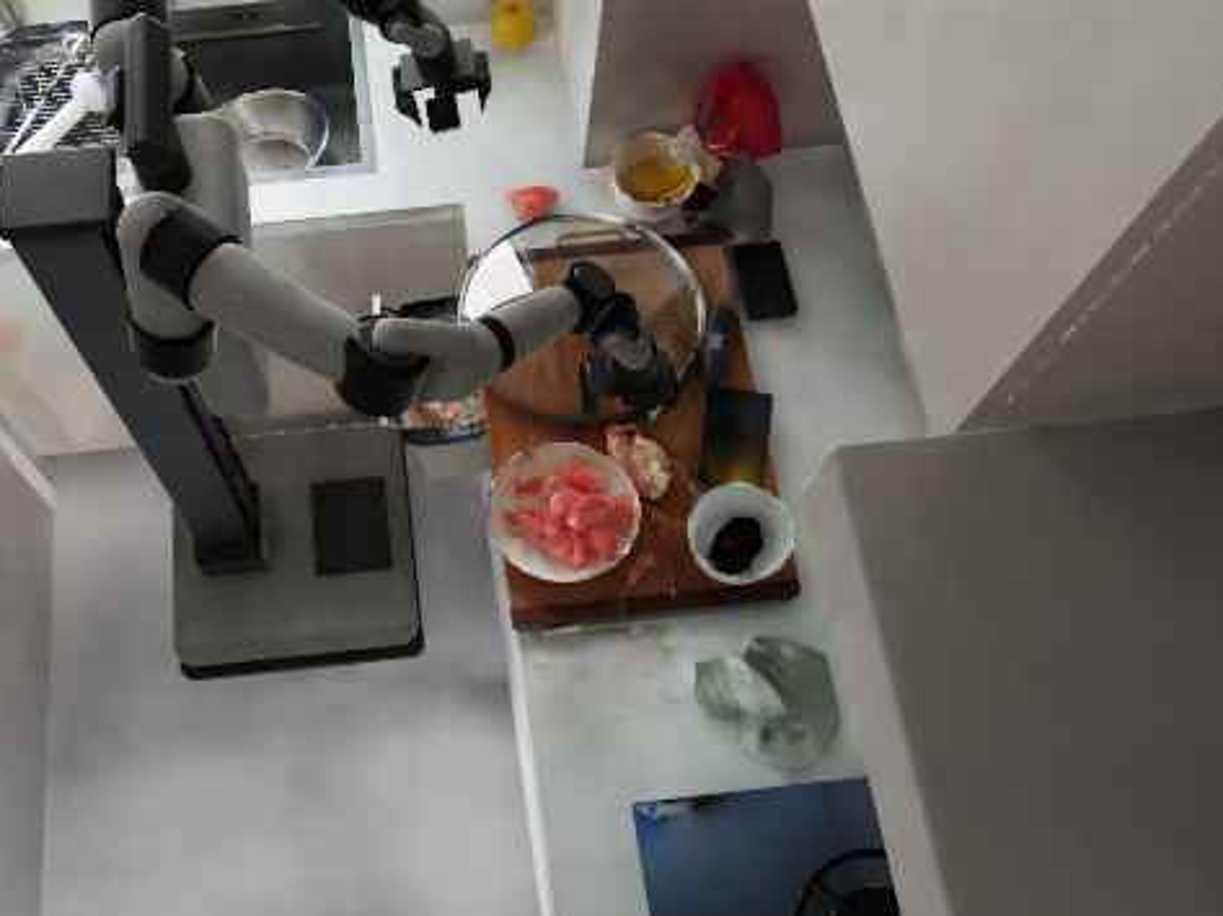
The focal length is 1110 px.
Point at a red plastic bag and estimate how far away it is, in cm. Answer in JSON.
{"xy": [735, 91], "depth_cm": 153.1}
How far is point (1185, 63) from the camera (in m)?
0.480
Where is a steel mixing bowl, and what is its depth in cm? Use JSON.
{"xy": [311, 125], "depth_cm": 196.4}
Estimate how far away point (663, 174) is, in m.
1.662
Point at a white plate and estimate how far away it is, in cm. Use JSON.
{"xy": [619, 482], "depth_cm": 147.4}
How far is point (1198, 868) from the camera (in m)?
0.576
